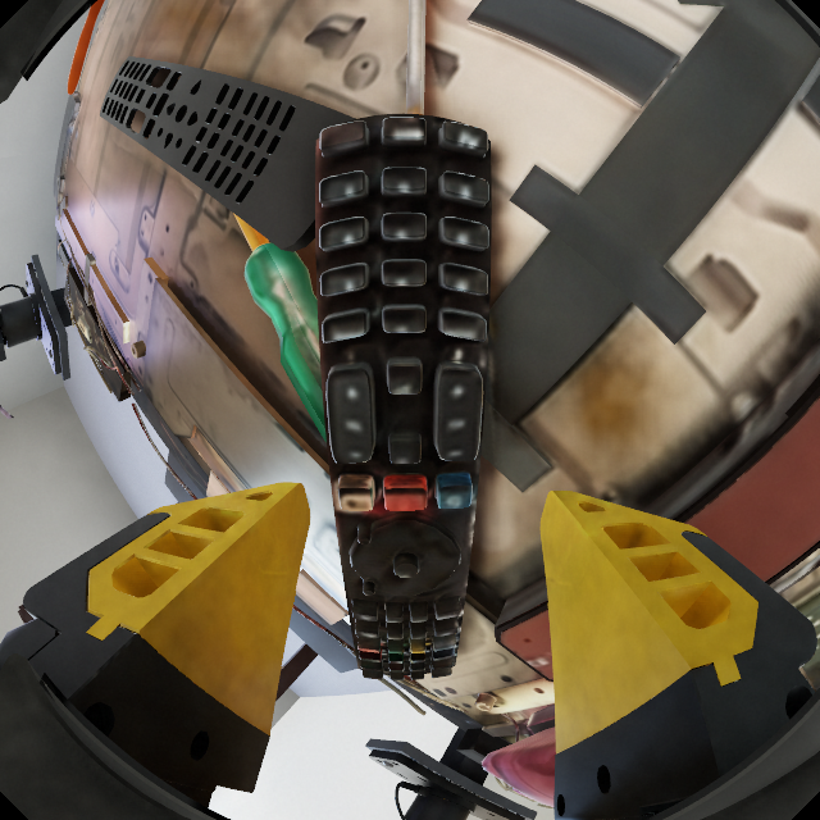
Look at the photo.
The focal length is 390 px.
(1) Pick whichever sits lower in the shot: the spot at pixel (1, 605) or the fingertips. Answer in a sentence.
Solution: In the shot, the spot at pixel (1, 605) appears lower than the fingertips.
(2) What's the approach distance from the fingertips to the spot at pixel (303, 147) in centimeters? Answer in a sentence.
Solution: That'd be 6.1 cm.
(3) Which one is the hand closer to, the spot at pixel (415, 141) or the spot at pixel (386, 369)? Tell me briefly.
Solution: The nearer one: the spot at pixel (386, 369).
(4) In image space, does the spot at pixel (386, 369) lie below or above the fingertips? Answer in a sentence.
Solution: In the picture, the spot at pixel (386, 369) is above the fingertips.
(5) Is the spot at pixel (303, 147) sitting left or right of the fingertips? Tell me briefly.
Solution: Left, as far as I can tell.
